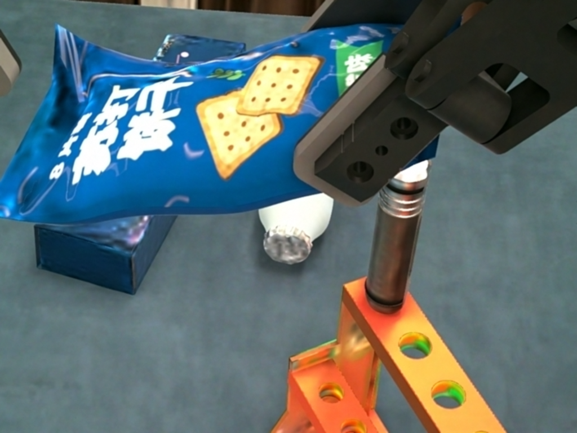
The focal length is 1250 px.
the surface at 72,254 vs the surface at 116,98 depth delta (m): 0.288
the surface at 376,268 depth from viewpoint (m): 0.474
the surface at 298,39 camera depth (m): 0.324
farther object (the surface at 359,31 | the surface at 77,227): surface at 77,227
